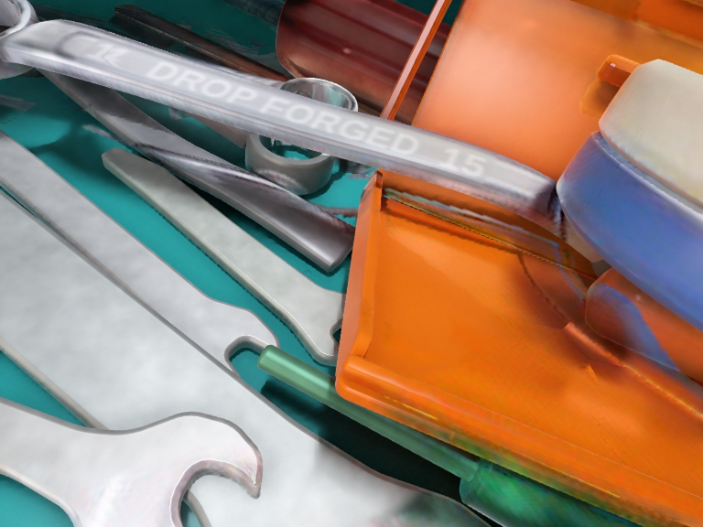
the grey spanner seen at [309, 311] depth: 3.7 inches
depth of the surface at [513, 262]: 3.6 inches
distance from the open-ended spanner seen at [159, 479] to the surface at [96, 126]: 3.9 inches
